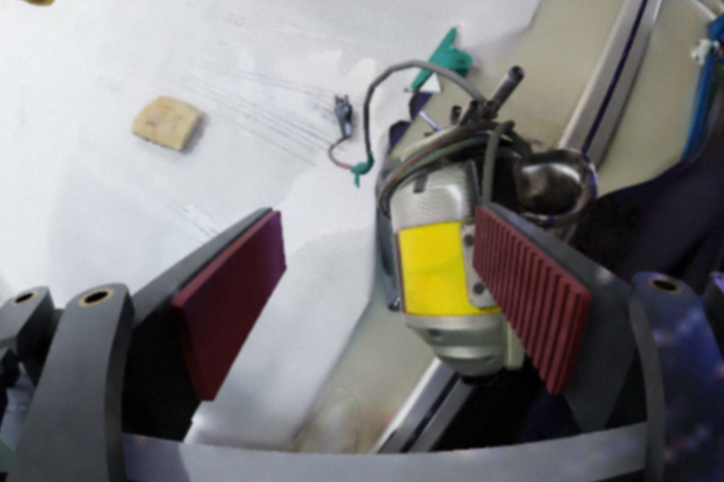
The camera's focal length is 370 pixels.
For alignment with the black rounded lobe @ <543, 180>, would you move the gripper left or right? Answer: Right
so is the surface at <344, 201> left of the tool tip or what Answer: Yes
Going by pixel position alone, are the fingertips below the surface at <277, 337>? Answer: No
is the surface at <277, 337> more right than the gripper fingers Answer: No
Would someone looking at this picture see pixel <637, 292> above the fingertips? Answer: No
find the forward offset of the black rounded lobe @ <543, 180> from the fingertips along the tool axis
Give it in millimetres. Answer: About 70 mm
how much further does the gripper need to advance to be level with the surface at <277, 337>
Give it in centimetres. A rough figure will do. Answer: About 33 cm
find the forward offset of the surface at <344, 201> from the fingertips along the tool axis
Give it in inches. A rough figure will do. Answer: About 16 in
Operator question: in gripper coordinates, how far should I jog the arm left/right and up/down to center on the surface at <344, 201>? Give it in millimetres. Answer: 44 mm left, 66 mm down
